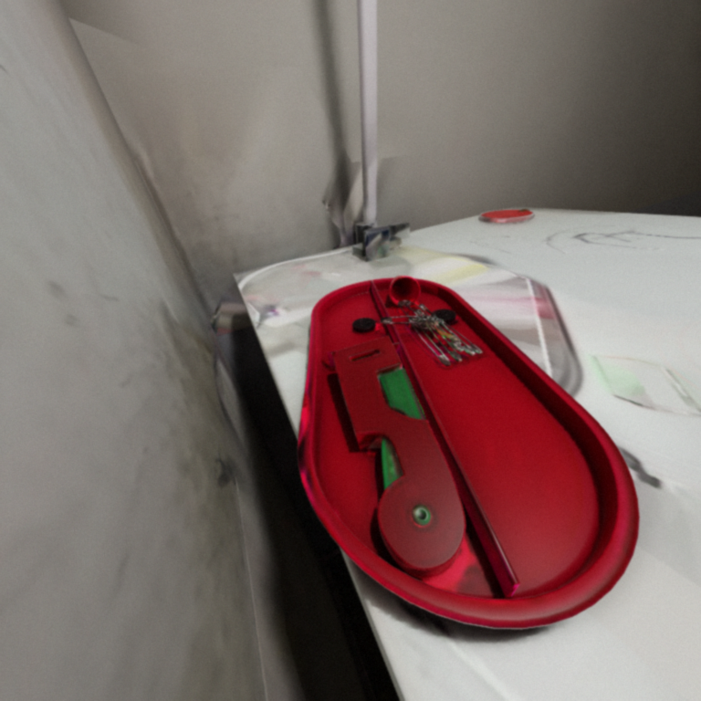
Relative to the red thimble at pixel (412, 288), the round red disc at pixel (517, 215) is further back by 12.8 cm.
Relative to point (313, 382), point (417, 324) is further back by 2.8 cm.
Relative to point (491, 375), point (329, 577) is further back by 52.0 cm.
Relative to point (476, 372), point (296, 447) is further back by 33.9 cm.
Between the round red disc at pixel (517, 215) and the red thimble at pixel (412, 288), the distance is 21.5 cm.
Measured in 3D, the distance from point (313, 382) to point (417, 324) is 5.5 cm.
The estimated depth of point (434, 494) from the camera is 5.4 cm.
